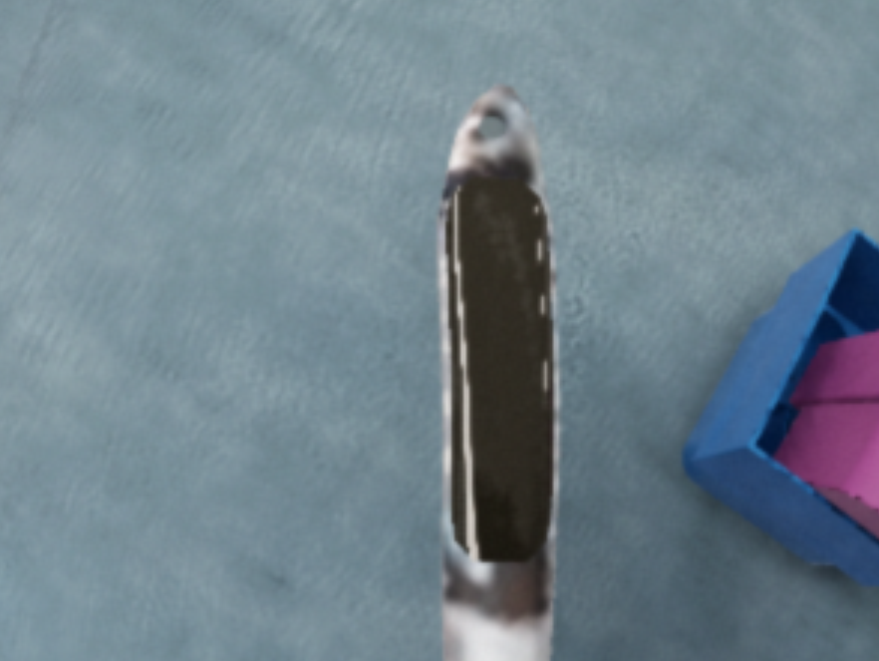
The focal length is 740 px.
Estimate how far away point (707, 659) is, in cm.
19.2
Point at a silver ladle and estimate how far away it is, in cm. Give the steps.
Pixel: (509, 282)
Edges: (442, 643), (549, 638)
Span in the image = √((549 - 442)² + (643 - 638)²) = 107 px
Actual span ≈ 1.6 cm
Depth = focal length × actual span / span in the image = 740 × 1.6 / 107 = 11.1 cm
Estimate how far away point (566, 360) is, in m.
0.203
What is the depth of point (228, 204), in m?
0.209
